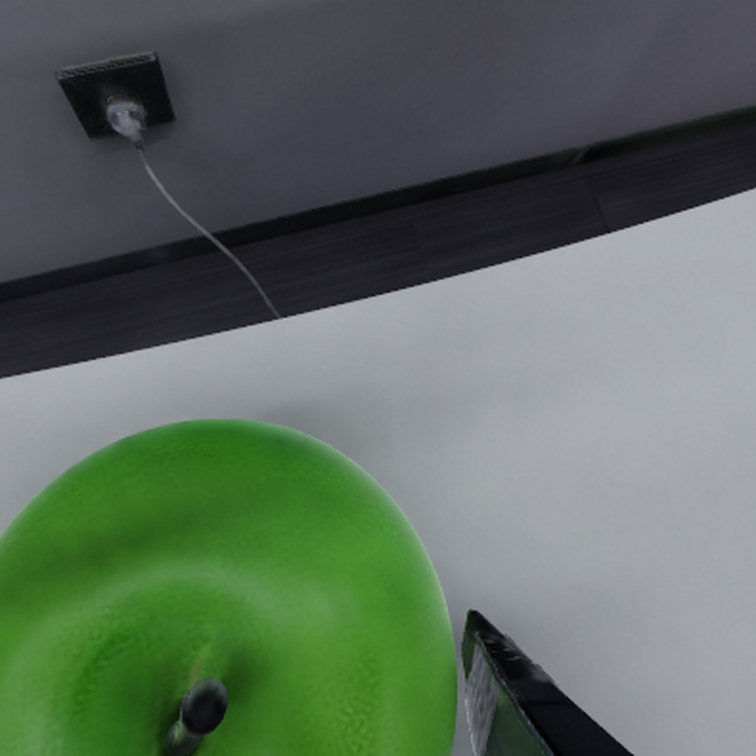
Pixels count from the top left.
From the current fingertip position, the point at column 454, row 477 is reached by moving 55 millimeters right, 3 millimeters up and 44 millimeters forward.
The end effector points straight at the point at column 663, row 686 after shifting 102 millimeters right and 39 millimeters down.
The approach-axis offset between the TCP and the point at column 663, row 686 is 18 millimeters.
